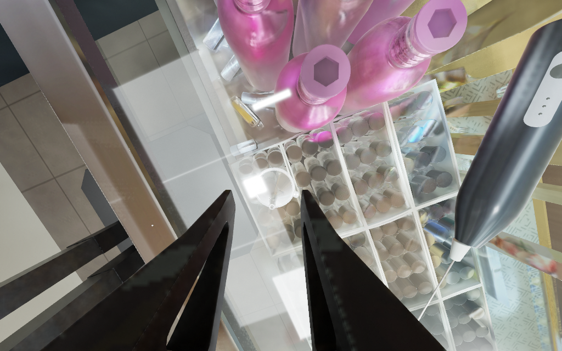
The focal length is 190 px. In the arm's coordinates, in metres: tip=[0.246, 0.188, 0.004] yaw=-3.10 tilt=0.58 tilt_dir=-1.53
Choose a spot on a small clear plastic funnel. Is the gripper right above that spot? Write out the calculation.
Small clear plastic funnel: pixel (274, 196)
Where the gripper would land: (270, 185)
Error right in the image ≈ 0.004 m
Error up in the image ≈ -0.003 m
Image right, in the arm's axes = (cos(yaw), sin(yaw)) = (cos(-3.10), sin(-3.10)) = (-0.999, -0.042)
Image up, in the arm's axes = (-sin(yaw), cos(yaw)) = (0.042, -0.999)
Move = error right × image right + error up × image up = 0.004 × (-0.999, -0.042) + (-0.003) × (0.042, -0.999) = (-0.004, 0.003) m
New position = tip + move = (0.246, 0.188) + (-0.004, 0.003) = (0.242, 0.191) m
Length of the move = √((-0.004)² + 0.003²) = 0.005 m
Lined up (within 0.02 m)? 0.005 < 0.02, so yes
